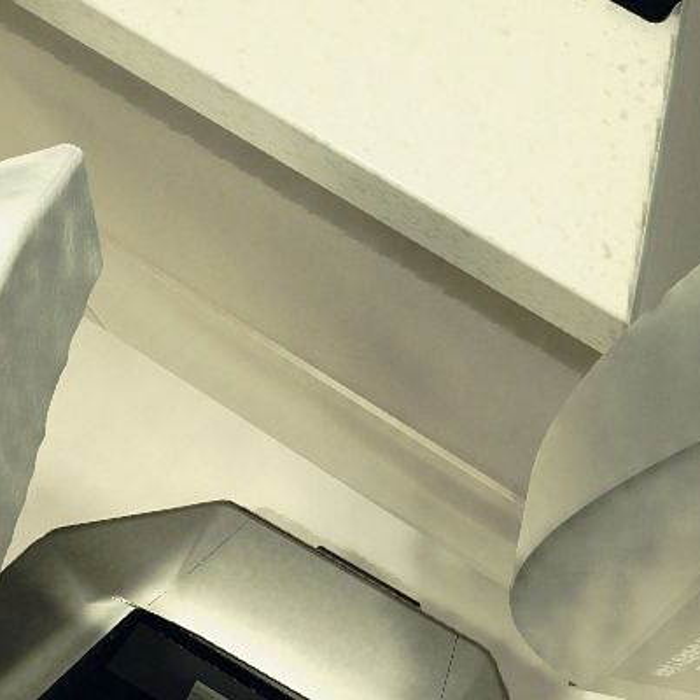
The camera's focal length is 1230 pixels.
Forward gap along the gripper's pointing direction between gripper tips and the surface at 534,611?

3.3 cm.

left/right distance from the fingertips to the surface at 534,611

0.9 cm to the left.

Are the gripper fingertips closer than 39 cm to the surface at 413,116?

Yes.

